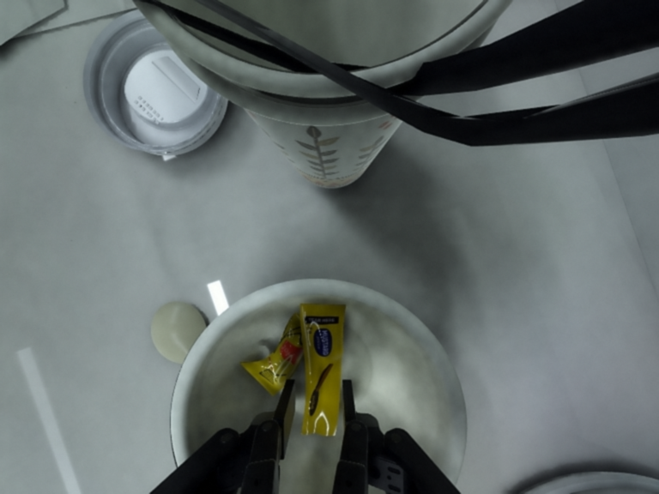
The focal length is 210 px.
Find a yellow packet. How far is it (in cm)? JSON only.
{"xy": [327, 340], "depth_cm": 13.9}
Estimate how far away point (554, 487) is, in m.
0.148
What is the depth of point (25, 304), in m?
0.165
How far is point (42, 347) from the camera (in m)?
0.165
